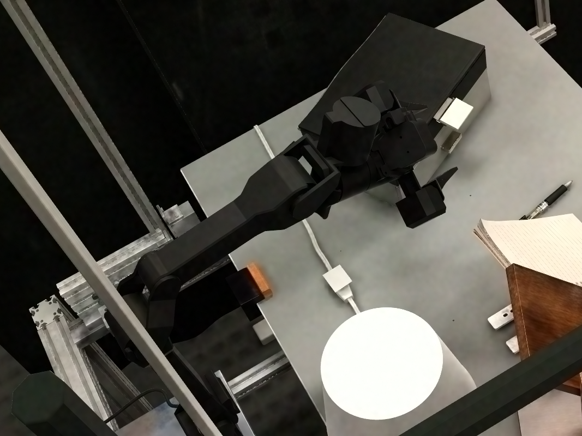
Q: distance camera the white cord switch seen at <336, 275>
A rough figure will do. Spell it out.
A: One hundred fifty-nine centimetres
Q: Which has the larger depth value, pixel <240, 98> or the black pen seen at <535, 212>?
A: Pixel <240, 98>
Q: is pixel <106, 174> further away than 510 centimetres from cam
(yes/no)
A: No
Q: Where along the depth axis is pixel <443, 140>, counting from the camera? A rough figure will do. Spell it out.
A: One hundred sixty-five centimetres
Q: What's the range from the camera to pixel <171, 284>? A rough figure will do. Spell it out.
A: One hundred twenty-five centimetres
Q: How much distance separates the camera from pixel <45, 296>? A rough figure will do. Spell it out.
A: Two hundred twenty-six centimetres
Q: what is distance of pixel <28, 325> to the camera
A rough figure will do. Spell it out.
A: Two hundred thirty-two centimetres
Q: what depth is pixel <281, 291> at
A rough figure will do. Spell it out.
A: One hundred sixty-two centimetres
